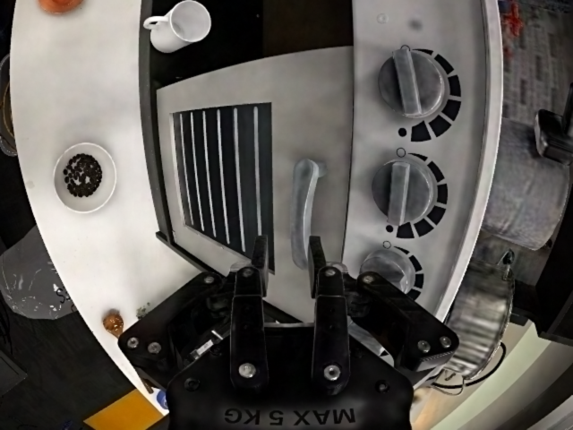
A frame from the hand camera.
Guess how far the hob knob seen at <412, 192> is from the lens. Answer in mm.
146 mm

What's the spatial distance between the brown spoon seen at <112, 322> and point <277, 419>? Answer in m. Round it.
0.57 m

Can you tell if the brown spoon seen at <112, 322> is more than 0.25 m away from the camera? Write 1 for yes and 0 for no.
1

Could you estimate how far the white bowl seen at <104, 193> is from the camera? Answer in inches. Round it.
14 in

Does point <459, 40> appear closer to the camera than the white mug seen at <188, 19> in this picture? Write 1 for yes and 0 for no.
1

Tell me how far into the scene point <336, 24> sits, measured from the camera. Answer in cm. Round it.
37 cm

